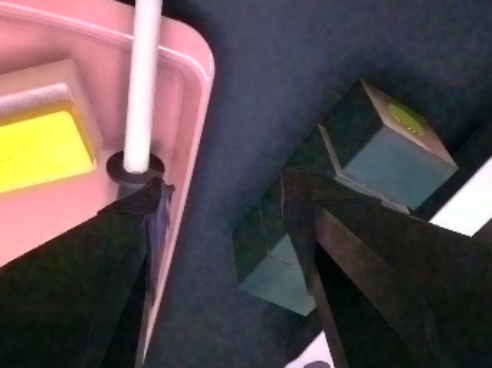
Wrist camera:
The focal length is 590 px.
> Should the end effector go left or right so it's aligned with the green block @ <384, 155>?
right
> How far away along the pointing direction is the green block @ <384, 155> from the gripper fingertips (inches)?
2.1
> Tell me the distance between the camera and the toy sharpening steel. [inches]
9.0
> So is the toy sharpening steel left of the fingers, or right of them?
left
